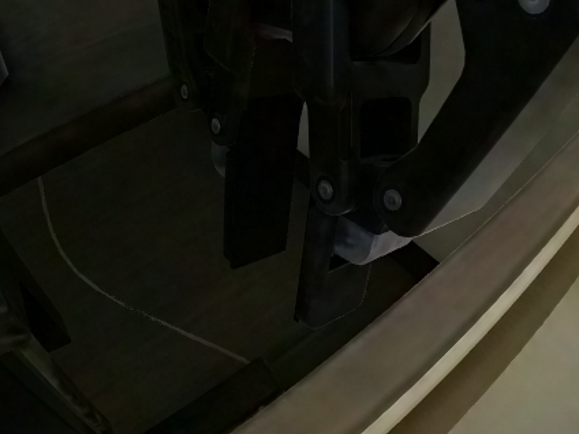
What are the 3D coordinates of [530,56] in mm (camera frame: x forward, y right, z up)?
(67, 36, 24)

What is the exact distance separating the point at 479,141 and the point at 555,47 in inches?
0.80

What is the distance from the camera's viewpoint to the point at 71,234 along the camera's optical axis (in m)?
1.02

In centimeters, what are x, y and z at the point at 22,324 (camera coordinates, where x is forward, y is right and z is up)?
(18.4, -10.7, -4.3)

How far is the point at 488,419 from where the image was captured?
0.28 meters

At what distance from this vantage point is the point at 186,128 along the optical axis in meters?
1.24

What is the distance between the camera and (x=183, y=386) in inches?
32.42

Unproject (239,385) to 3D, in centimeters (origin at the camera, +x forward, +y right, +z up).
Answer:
(73.7, -7.5, -25.3)

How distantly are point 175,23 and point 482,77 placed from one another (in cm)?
10.1

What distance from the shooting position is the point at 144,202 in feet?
3.56

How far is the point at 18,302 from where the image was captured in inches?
7.62

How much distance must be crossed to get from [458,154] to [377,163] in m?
0.03

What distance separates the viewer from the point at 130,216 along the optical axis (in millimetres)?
1058

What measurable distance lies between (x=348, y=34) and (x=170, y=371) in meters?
0.83

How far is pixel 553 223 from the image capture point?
14.6 centimetres

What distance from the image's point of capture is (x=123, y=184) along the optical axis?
1.12m
